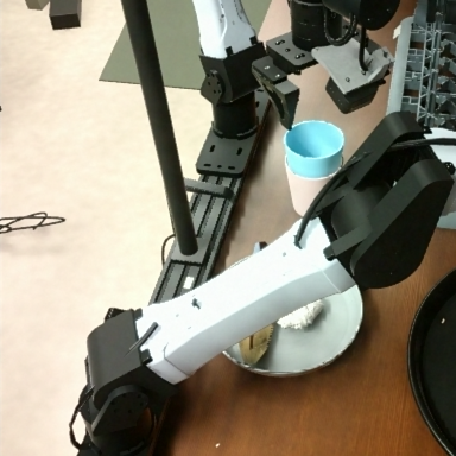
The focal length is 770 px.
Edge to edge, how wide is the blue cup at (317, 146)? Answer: about 2.8 inches
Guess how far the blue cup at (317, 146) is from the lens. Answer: about 40.0 inches
